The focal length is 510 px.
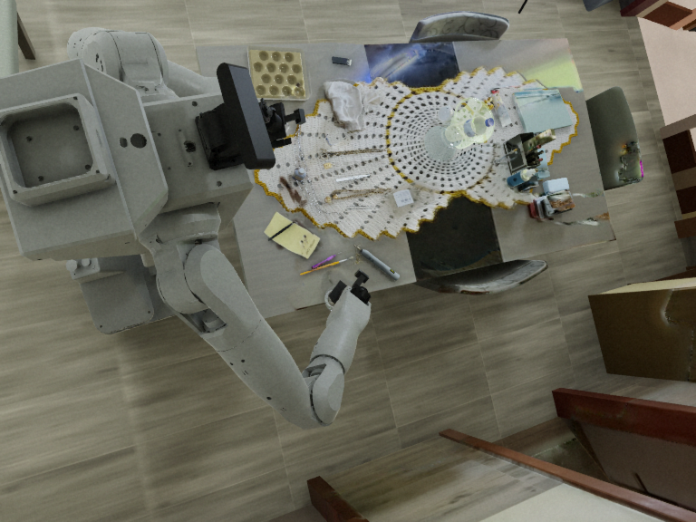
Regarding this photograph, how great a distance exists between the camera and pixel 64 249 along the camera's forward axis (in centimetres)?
75.3

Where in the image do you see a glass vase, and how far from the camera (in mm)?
(436, 142), 1999 mm

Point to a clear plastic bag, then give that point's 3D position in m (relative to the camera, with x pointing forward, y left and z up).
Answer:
[392,202], at (1.949, -0.172, 0.223)

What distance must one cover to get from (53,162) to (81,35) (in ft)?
1.648

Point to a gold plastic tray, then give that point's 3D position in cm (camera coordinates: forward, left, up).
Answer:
(270, 76), at (182.8, 27.8, 66.1)

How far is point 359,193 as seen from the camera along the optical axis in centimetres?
190.8

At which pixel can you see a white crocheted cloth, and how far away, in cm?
[292,197], 181.6 cm

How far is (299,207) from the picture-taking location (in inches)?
71.66

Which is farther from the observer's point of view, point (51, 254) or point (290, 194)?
point (290, 194)

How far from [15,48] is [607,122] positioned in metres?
2.542

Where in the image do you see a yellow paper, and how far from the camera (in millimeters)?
(298, 236), 1806 millimeters

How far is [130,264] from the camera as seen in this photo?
77.31 inches

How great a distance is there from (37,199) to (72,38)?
60.9 cm

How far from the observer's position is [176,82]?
1354 millimetres

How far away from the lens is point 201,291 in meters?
0.918

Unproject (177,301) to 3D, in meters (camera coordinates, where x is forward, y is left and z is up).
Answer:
(0.938, 0.314, -0.074)

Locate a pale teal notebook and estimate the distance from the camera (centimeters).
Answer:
(536, 112), 222.7 centimeters

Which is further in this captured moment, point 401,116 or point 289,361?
point 401,116

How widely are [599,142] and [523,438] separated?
1702 mm

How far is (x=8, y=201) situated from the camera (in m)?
0.727

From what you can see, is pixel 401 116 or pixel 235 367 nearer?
pixel 235 367

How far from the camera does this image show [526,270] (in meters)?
2.096

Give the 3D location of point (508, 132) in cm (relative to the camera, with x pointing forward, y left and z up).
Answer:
(218.7, -69.0, 55.0)
